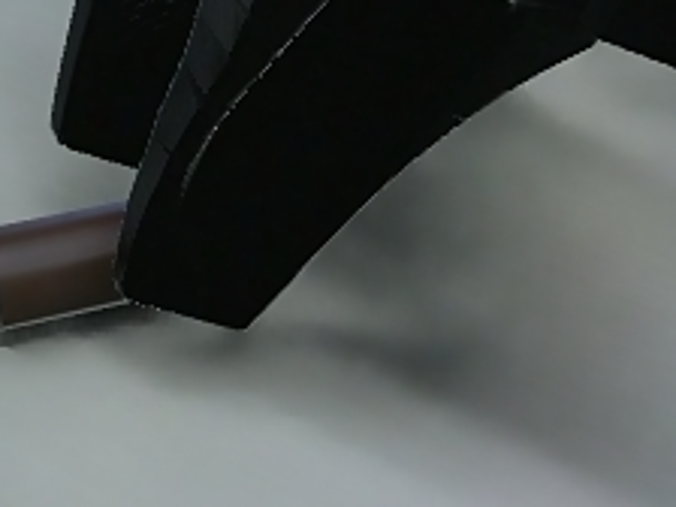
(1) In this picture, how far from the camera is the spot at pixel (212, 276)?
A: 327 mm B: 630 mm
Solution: A: 327 mm
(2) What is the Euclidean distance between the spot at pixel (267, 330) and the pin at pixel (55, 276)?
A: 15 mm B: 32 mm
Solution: B: 32 mm
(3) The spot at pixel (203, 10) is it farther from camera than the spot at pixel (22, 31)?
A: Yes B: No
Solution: B: No
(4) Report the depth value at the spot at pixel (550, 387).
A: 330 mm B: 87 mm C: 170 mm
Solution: A: 330 mm
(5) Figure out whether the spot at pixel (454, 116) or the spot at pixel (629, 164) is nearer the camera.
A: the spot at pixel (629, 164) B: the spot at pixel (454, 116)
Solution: B: the spot at pixel (454, 116)
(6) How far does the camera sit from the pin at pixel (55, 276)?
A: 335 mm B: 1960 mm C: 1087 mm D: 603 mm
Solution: A: 335 mm
